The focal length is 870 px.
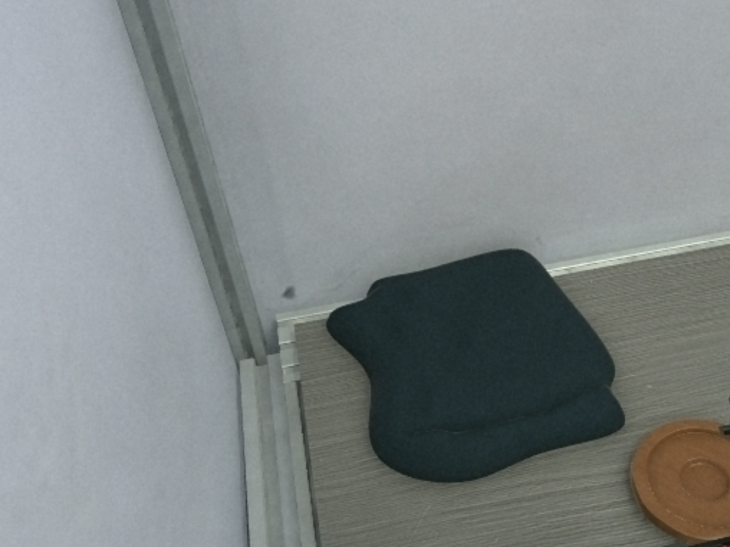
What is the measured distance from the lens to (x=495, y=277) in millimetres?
787

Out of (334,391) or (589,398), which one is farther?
(334,391)

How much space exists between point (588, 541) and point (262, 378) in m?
0.352

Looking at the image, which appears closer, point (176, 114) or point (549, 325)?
point (176, 114)

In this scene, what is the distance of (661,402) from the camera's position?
2.252ft

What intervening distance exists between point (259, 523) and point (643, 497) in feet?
0.977

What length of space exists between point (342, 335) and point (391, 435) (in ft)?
0.431

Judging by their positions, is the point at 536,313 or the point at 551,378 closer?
the point at 551,378

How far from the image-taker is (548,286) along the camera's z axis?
76.7 centimetres

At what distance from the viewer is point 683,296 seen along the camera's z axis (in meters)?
0.774

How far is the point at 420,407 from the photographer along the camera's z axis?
682mm

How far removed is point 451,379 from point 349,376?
0.100 m

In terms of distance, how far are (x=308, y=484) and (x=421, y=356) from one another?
0.135m

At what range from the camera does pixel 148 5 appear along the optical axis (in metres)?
0.627

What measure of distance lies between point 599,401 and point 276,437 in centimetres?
27.7

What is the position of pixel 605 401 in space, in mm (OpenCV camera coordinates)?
(189, 101, 666)

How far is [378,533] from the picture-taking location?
0.633 metres

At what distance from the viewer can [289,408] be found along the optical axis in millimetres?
751

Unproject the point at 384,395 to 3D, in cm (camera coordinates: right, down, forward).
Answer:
(1.6, 9.8, 69.8)

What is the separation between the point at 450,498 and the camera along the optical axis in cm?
64.6

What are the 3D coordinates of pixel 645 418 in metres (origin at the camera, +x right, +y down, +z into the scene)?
(0.226, 0.117, 0.677)
